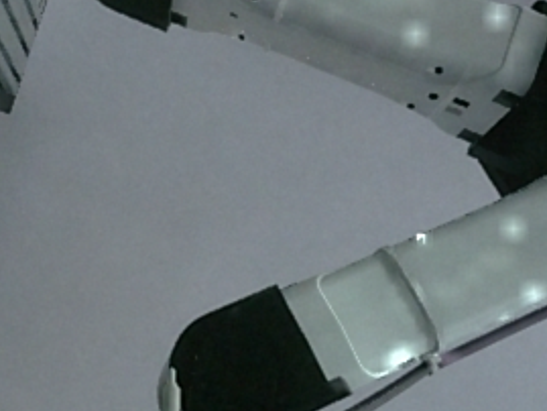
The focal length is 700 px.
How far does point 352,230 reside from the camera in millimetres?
747

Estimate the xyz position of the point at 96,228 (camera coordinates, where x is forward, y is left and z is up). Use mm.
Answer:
(701, 180, -23)

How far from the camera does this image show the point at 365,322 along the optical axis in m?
0.325

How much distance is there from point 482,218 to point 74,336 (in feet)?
1.470

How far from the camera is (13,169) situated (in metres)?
0.696

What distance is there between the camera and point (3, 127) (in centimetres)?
70.2

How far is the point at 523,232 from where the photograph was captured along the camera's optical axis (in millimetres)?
366

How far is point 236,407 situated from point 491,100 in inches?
8.76

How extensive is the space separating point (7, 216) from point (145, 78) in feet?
0.668

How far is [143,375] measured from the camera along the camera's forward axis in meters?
0.683

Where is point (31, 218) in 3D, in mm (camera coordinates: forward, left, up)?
(690, 247, -12)

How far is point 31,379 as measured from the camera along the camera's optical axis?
662 mm

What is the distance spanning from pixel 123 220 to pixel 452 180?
0.341 metres

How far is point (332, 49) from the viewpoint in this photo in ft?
1.347

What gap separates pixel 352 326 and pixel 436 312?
0.142 ft

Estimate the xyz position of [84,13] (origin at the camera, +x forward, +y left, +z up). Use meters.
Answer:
(0.738, 0.200, 0.202)

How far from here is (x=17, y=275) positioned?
0.678m
